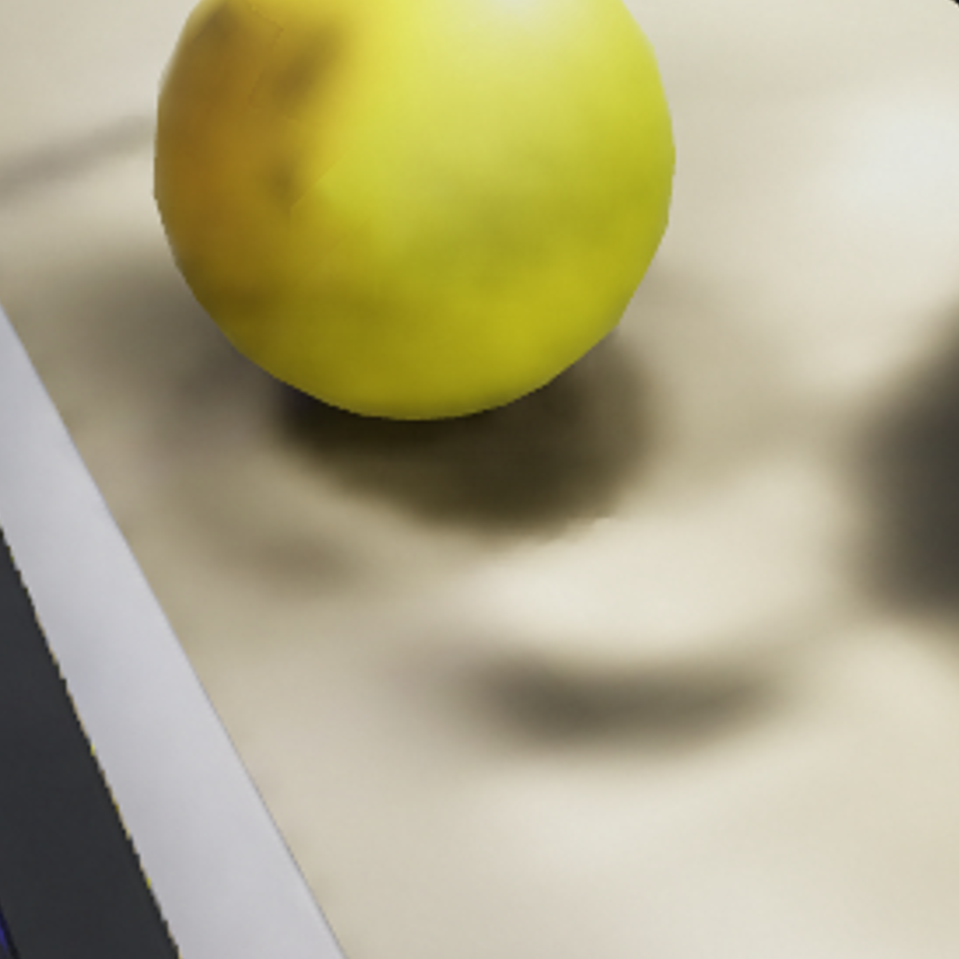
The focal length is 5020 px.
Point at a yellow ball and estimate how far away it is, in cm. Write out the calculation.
Pixel: (449, 243)
Opposite edges: (154, 155), (675, 155)
Apparent size = 675 − 154 = 521 px
Actual size ≈ 4.1 cm
Distance = focal length × actual size ÷ apparent size = 5020 × 4.1 ÷ 521 = 39.5 cm
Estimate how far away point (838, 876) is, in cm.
35.3
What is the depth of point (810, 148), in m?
0.442
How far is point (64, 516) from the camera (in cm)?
37.8
